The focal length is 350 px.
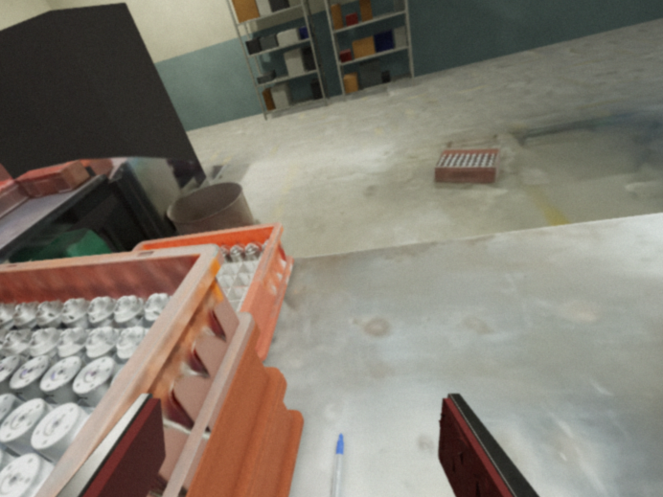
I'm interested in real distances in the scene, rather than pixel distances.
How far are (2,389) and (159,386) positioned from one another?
7.69 inches

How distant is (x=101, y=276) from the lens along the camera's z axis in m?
0.426

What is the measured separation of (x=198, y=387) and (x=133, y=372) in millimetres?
103

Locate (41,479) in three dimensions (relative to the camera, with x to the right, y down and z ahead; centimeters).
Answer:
(-22.1, 17.6, 25.1)

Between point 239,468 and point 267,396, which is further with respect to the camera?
point 267,396

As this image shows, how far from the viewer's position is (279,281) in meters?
0.865

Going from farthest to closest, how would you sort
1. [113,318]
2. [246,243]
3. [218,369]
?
[246,243] > [113,318] > [218,369]

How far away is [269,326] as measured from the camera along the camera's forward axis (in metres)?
0.760

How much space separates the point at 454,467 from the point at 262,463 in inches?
16.16

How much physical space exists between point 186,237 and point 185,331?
2.183ft

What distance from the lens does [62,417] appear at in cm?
28.4

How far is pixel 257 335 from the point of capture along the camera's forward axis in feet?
1.471

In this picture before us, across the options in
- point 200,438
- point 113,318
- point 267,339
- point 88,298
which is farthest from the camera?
point 267,339

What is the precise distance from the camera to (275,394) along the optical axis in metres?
0.491

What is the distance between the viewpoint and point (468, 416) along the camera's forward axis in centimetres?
10.2

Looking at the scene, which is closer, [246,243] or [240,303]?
[240,303]

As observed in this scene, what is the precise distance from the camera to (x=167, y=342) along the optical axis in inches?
11.40

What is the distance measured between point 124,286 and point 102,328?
67mm

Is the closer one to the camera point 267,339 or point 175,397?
point 175,397

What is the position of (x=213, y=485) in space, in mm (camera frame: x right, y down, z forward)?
(-127, 248, 362)

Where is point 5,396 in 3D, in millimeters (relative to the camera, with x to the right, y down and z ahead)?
(-317, 145, 316)

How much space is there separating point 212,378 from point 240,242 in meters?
0.581

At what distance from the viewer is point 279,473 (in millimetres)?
514
